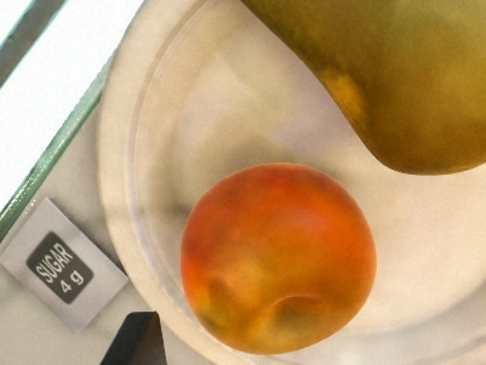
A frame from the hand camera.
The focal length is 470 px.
What's the approach distance from the fingertips to the sugar packet at pixel x=63, y=252 (mm)?
85 millimetres
what in-plane offset gets the end effector aligned with the round fruit at pixel x=270, y=260 in the wrist cam view
Use mm.
18 millimetres to the left, 5 millimetres up
What move in the plane normal to the approach direction makes the tool tip face the green fruit at pixel x=410, y=34 head-on (mm)?
23 millimetres to the right, 71 millimetres up
Is the target, the sugar packet at pixel x=63, y=252, left or right of where the fingers are?
Left
how far in front of the tool tip is the round fruit at pixel x=270, y=260, along the approach
Use mm.
19 millimetres
How far must the jaws travel forward to reach the level of the green fruit at pixel x=410, y=34 (mm)?
35 millimetres
How far past the fingertips, in the pointing direction, is the spot at x=384, y=193 (mm)?
90 millimetres
Do you know how far the fingertips are from the spot at x=273, y=344 (mm)?
50 millimetres
